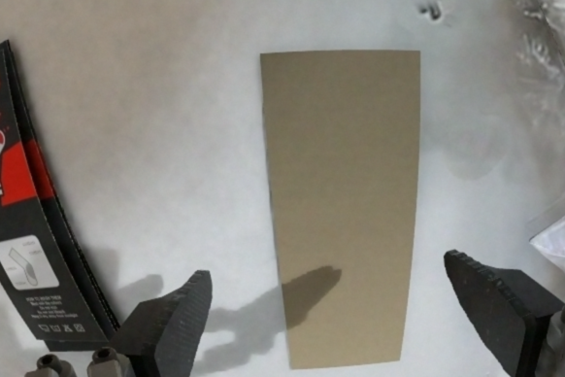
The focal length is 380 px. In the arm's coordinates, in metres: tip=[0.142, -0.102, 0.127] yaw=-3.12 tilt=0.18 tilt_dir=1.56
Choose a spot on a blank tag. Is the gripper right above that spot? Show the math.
Blank tag: at (354, 157)
Spot straight below the gripper: (320, 224)
Error right in the image ≈ 0.017 m
Error up in the image ≈ 0.031 m
Image right, in the arm's axes = (cos(yaw), sin(yaw)) = (cos(-3.12), sin(-3.12)) = (-1.000, -0.022)
Image up, in the arm's axes = (-sin(yaw), cos(yaw)) = (0.022, -1.000)
Move = error right · image right + error up · image up = 0.017 · (-1.000, -0.022) + 0.031 · (0.022, -1.000) = (-0.016, -0.031) m
Goal = tip + move = (0.142, -0.102) + (-0.016, -0.031) = (0.126, -0.133) m
Distance to move = √((-0.016)² + (-0.031)²) = 0.035 m
Lined up (within 0.02 m)? 0.035 ≥ 0.02, so no
